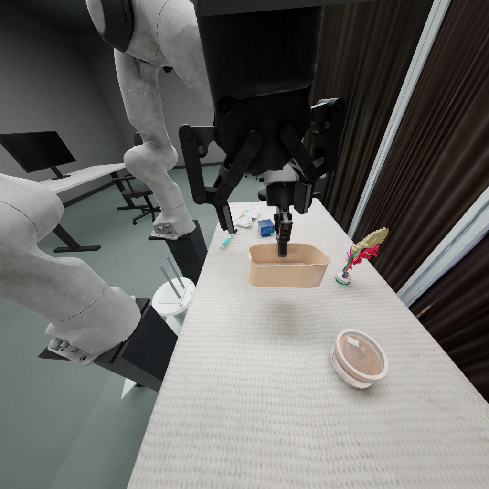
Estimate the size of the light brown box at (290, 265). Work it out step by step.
Physical size ≈ 14.8 cm
Opposite edges: (249, 265), (327, 265)
Size in the image = 327 - 249 = 78 px
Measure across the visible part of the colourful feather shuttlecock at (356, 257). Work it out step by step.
Physical size ≈ 19.5 cm
Opposite edges: (335, 278), (386, 228)
Size in the image = √((386 - 335)² + (278 - 228)²) = 71 px
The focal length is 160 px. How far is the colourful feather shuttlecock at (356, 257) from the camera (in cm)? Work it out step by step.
Depth = focal length · physical size / size in the image = 160 · 19.5 / 71 = 43.9 cm
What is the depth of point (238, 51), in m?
0.084
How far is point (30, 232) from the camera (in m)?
0.253
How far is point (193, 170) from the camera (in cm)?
12.8
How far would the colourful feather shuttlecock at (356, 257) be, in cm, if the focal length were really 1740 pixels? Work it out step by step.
Depth = focal length · physical size / size in the image = 1740 · 19.5 / 71 = 477.9 cm
